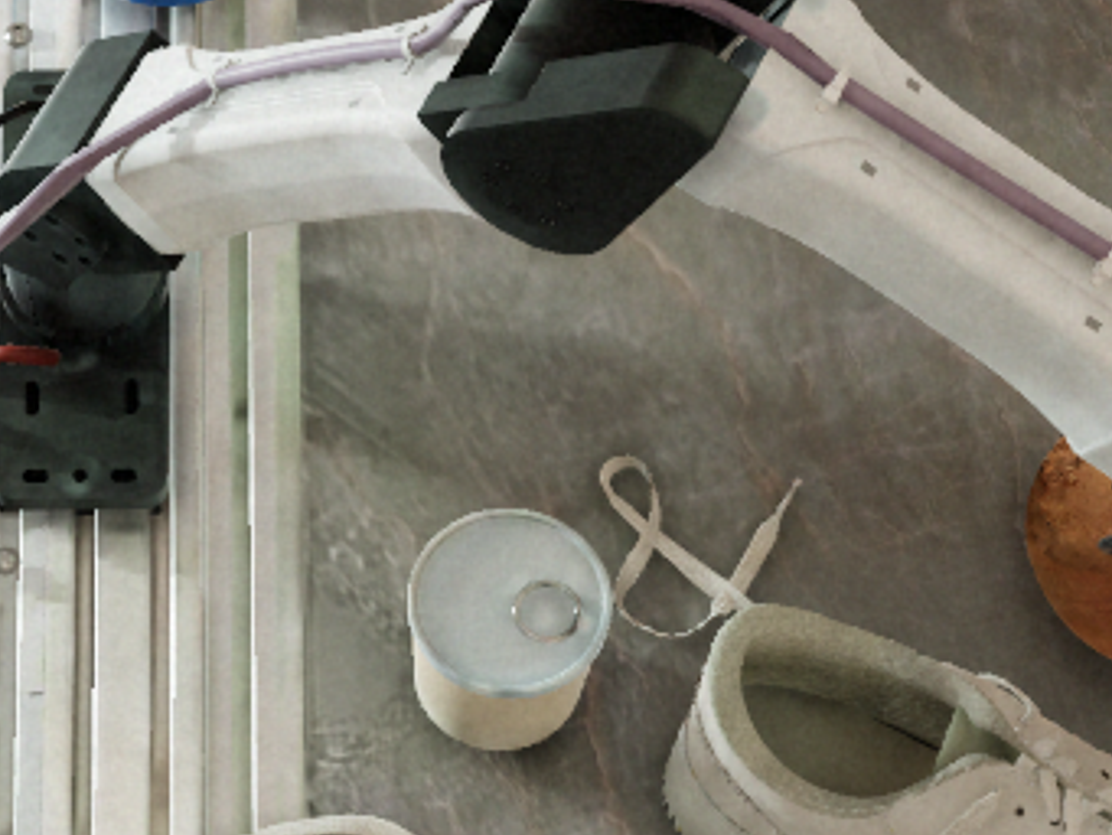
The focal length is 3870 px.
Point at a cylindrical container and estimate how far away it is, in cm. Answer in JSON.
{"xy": [546, 601], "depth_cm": 142.2}
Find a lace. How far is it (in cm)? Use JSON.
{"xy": [699, 575], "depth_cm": 151.1}
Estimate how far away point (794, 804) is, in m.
1.382
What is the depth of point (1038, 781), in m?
1.365
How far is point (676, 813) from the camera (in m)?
1.461
